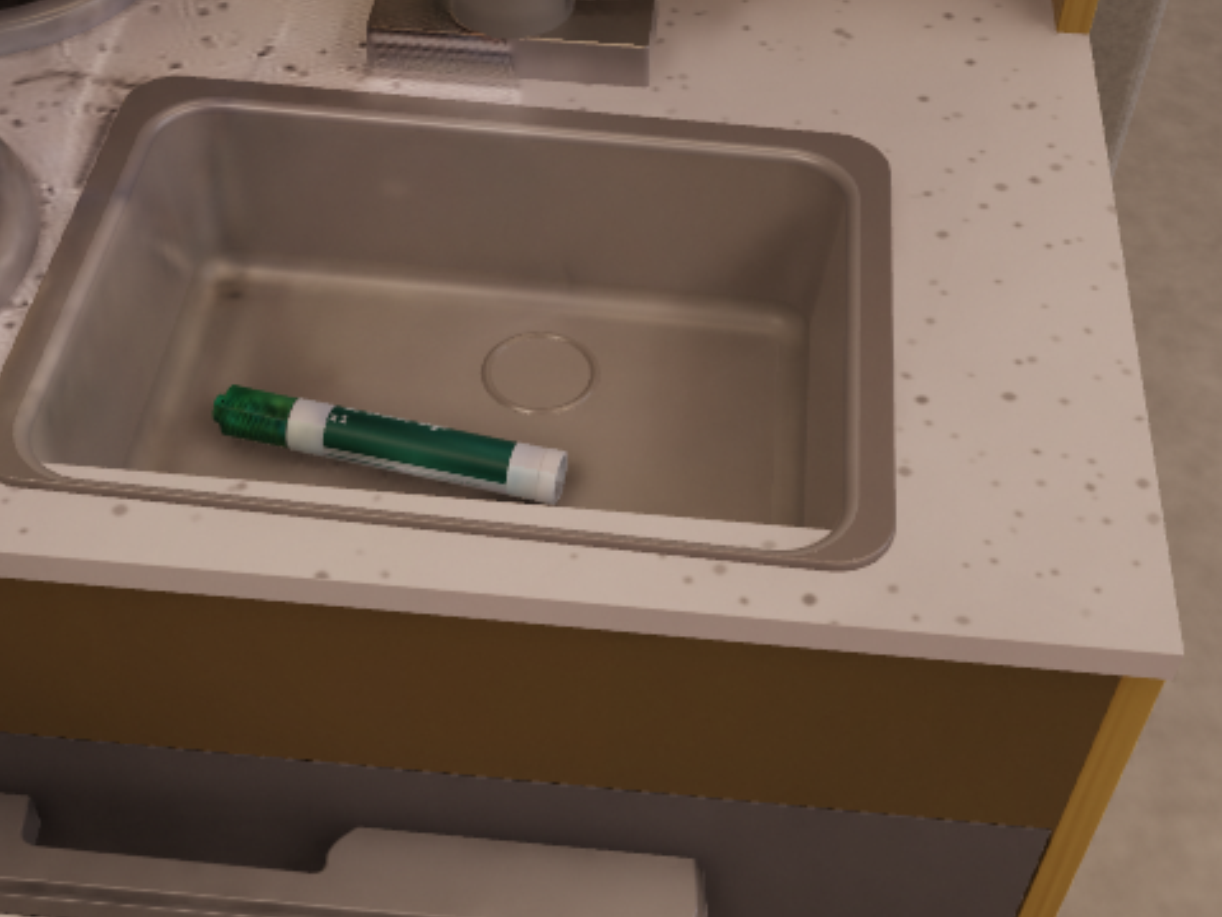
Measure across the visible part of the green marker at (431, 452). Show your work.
Physical size ≈ 9.3 cm
Edge pixels: (288, 423), (565, 479)
Size in pixels = √((565 - 288)² + (479 - 423)²) = 283 px
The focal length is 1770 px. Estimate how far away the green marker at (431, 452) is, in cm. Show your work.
Distance = focal length × physical size / size in pixels = 1770 × 9.3 / 283 = 58.2 cm
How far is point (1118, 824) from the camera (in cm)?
112.8
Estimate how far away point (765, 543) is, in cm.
47.8
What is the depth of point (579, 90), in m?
0.608
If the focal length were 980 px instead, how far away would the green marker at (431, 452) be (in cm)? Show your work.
Distance = focal length × physical size / size in pixels = 980 × 9.3 / 283 = 32.2 cm
